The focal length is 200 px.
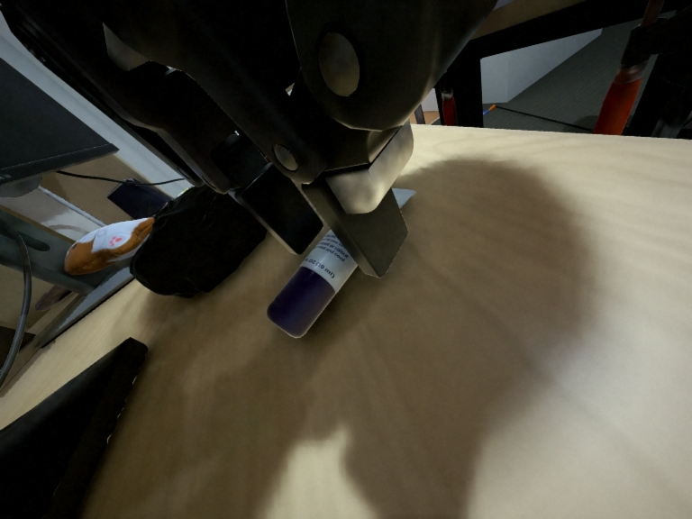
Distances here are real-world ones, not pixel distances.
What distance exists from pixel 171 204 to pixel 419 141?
202 mm

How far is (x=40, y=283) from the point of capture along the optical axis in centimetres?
51.1

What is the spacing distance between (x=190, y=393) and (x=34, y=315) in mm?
758

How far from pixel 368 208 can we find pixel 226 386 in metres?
0.09

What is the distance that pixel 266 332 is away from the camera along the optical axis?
0.296ft

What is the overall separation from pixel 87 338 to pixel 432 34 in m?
0.36

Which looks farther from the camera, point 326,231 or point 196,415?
point 326,231

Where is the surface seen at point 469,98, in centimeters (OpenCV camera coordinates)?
(26.1, -33.9, 42.7)

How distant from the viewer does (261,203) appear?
0.08m

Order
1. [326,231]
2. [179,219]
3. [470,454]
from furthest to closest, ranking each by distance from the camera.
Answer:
[179,219] → [326,231] → [470,454]

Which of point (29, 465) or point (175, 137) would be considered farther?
point (29, 465)

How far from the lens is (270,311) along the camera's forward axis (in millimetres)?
67

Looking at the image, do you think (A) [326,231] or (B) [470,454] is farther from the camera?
(A) [326,231]

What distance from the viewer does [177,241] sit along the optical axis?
0.440 ft

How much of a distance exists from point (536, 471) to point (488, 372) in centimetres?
1.6

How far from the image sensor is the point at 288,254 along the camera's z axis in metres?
0.12

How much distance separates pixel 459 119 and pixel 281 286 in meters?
0.56

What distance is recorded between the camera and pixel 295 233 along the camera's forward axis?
94 millimetres

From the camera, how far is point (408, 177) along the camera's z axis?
0.367ft

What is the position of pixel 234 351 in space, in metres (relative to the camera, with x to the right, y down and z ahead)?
(-0.051, 0.042, 0.092)

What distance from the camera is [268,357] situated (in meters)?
0.08

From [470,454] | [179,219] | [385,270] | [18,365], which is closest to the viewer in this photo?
[470,454]

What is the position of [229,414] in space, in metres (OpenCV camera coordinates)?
(-0.042, 0.056, 0.073)
